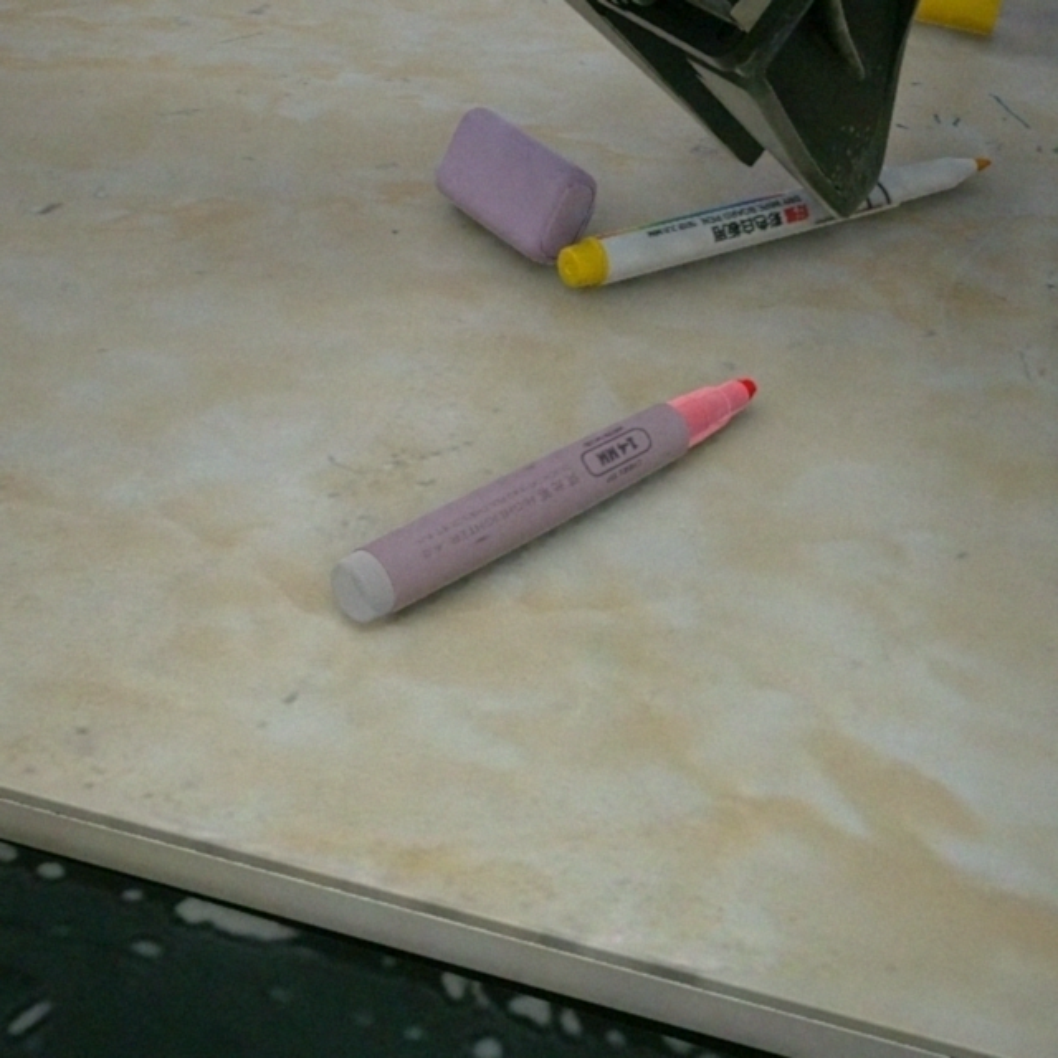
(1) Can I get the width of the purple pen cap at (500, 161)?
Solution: 2.3 cm
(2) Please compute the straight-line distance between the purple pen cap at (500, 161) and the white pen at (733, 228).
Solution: 5.6 cm
